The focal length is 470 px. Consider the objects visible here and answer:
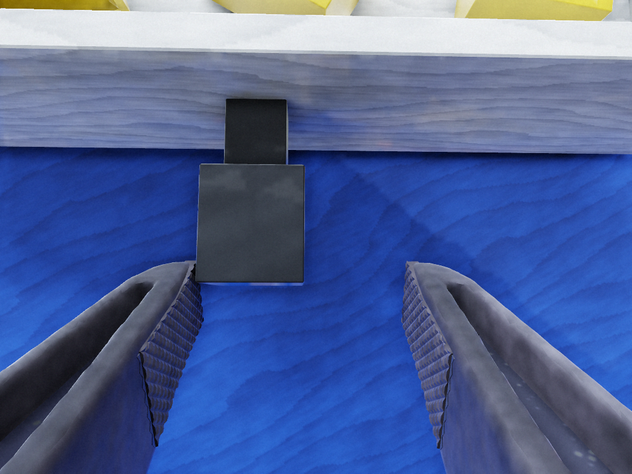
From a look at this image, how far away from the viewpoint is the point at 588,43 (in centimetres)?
6.3

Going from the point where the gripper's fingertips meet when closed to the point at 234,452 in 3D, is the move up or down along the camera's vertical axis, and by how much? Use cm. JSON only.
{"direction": "down", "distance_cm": 3.8}

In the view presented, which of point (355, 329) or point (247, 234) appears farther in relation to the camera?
point (355, 329)

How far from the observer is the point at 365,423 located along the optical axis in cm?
10.4

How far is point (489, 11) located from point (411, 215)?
0.04 m

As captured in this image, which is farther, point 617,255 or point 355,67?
point 617,255

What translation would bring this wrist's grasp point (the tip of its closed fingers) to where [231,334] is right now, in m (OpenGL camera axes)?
(-0.017, -0.013, -0.033)

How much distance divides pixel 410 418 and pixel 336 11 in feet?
0.28

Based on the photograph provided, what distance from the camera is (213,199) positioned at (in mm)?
70

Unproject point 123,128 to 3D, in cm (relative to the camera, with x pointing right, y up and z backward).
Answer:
(-3.7, 2.1, -9.0)

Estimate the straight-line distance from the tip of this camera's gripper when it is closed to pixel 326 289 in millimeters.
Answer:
35

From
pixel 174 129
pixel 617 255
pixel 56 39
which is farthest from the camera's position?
pixel 617 255

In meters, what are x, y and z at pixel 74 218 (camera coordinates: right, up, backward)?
(-0.056, 0.004, -0.108)

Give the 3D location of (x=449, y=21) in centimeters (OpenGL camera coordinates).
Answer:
(1.8, 2.9, -6.3)

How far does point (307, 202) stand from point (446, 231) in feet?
0.11

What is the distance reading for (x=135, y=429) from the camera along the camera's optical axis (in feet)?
0.16

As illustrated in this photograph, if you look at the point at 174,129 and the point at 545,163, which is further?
the point at 545,163

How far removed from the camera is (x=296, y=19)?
62mm

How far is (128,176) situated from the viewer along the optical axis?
0.360ft

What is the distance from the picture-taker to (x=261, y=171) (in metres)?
0.07

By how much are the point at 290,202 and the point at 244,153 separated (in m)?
0.01

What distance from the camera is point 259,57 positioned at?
63mm

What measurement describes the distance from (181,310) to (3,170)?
0.245 feet

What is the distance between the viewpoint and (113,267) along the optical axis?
4.21 inches

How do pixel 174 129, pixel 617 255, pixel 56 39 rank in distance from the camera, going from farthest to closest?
pixel 617 255 > pixel 174 129 > pixel 56 39

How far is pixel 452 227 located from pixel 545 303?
0.03 metres

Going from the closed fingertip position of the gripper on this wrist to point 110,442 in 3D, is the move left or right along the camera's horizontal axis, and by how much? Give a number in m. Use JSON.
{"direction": "left", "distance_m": 0.017}
